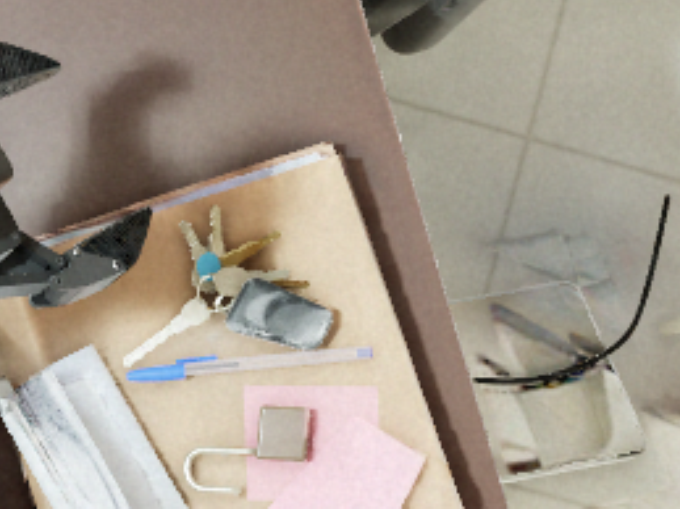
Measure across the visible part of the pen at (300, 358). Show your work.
True size: about 11.7 cm
Edges: (184, 369), (372, 352)
Apparent size = sqrt((372 - 184)^2 + (369 - 352)^2) = 189 px
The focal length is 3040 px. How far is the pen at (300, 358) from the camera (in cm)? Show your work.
Depth = focal length * true size / apparent size = 3040 * 11.7 / 189 = 188.2 cm
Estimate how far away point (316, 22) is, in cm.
197.1
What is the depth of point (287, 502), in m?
1.870
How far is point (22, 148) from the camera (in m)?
1.936
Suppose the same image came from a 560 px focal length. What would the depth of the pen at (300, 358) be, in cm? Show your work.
Depth = focal length * true size / apparent size = 560 * 11.7 / 189 = 34.7 cm
